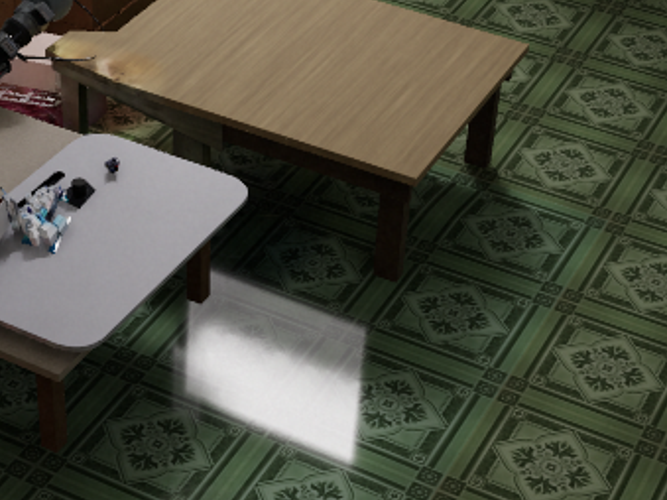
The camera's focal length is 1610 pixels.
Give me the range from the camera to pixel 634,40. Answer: 4.30 m.
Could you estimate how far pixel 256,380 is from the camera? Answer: 3.12 m.
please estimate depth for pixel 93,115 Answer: 3.80 m.
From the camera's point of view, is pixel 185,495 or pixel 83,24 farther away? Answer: Pixel 83,24.
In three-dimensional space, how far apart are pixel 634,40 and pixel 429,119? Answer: 1.16 m.
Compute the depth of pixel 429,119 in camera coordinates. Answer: 3.35 m.
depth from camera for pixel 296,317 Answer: 3.29 m.
